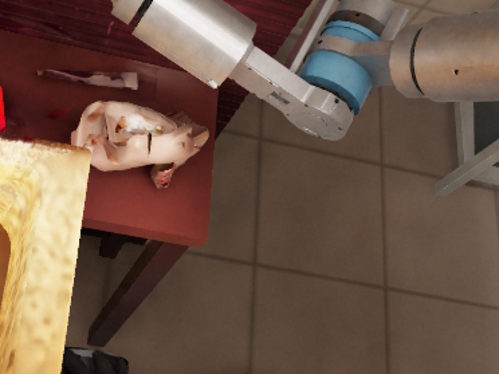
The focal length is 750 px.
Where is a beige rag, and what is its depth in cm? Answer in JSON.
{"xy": [148, 136], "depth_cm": 90.0}
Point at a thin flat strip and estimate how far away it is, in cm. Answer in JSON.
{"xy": [114, 77], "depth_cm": 99.6}
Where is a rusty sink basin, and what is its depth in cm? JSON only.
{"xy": [47, 224], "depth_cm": 71.4}
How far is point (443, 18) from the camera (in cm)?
63.1
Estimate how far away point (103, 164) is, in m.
0.92
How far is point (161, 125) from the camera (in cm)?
89.8
